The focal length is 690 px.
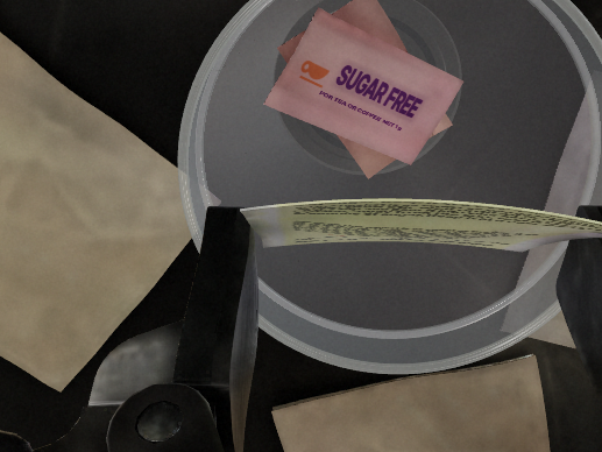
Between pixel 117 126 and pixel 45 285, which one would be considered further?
pixel 45 285

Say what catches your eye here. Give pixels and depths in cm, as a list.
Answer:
- pink packet (390, 117): 22.9 cm
- yellow packet (476, 231): 10.8 cm

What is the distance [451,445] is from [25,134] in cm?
20.7

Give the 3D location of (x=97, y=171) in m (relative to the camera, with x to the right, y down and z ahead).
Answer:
(-0.075, -0.020, 0.255)

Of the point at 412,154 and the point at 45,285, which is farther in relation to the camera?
the point at 45,285

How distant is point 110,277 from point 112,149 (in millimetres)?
51

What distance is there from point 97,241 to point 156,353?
179 millimetres

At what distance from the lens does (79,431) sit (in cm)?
8.8

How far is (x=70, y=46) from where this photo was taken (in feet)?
0.790

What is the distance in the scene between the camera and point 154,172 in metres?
0.255

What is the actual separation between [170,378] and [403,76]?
0.154 meters

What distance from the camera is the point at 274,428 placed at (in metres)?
0.296

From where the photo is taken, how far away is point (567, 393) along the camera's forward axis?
0.943 ft

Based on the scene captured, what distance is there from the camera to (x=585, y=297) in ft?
0.378

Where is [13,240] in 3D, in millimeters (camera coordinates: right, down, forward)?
(-109, 5, 266)

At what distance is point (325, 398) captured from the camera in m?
0.283

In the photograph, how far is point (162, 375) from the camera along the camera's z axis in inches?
3.70
